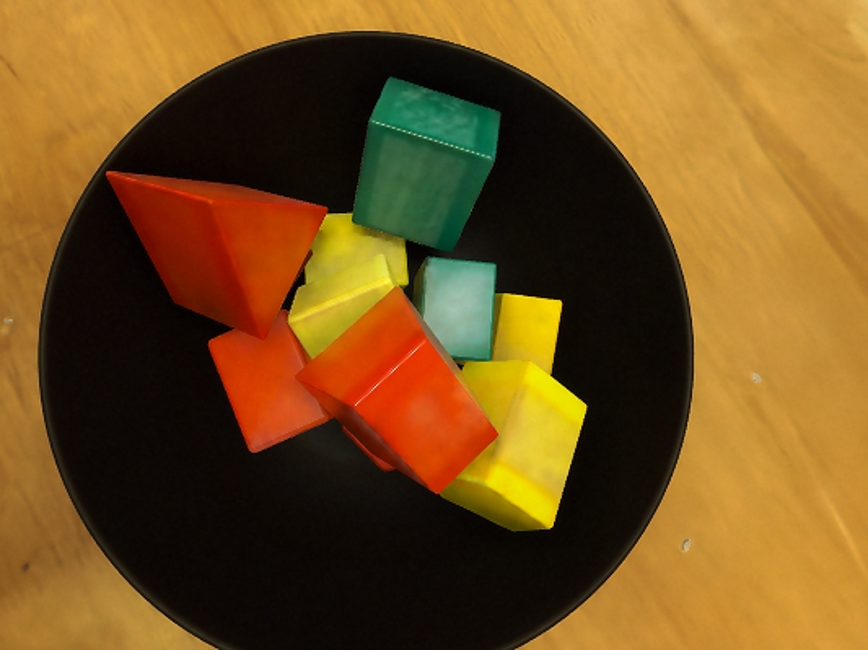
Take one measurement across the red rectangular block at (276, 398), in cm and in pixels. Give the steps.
True size ≈ 3.4 cm
Opposite edges: (249, 334), (293, 436)
Apparent size = √((293 − 249)² + (436 − 334)²) = 111 px
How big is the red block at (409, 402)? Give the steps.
True size ≈ 5.0 cm
Opposite edges: (345, 330), (466, 467)
Apparent size = √((466 − 345)² + (467 − 330)²) = 183 px
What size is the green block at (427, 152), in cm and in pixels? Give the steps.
True size ≈ 4.7 cm
Opposite edges: (400, 237), (446, 94)
Apparent size = √((446 − 400)² + (237 − 94)²) = 150 px
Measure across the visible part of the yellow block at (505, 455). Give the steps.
True size ≈ 5.2 cm
Opposite edges: (487, 519), (532, 361)
Apparent size = √((532 − 487)² + (519 − 361)²) = 164 px
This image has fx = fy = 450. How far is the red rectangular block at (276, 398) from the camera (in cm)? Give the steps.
Depth = focal length × true size ÷ apparent size = 450 × 3.4 ÷ 111 = 13.8 cm
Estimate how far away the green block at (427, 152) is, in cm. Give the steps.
Depth = focal length × true size ÷ apparent size = 450 × 4.7 ÷ 150 = 14.1 cm
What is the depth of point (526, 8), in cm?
21.1
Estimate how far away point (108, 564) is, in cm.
16.7
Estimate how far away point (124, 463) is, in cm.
12.6
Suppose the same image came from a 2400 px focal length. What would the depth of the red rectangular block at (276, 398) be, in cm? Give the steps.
Depth = focal length × true size ÷ apparent size = 2400 × 3.4 ÷ 111 = 73.5 cm
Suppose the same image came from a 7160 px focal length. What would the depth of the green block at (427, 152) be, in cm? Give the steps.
Depth = focal length × true size ÷ apparent size = 7160 × 4.7 ÷ 150 = 224.3 cm
